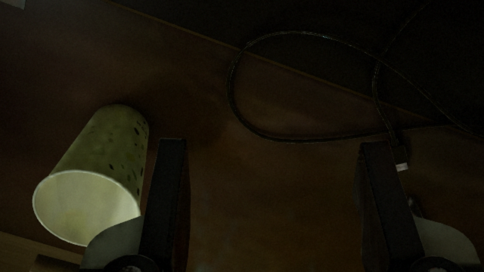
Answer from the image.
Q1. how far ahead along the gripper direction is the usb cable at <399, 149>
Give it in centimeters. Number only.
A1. 28.2

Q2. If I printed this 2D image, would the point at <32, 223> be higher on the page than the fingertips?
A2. No

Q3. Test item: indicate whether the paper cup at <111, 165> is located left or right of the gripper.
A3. left

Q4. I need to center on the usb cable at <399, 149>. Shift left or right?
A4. right

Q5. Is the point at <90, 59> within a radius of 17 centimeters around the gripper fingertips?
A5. No

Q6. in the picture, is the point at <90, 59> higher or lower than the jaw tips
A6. Higher

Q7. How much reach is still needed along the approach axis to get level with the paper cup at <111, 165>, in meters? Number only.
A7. 0.215

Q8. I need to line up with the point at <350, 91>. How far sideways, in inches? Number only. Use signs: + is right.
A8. +3.5

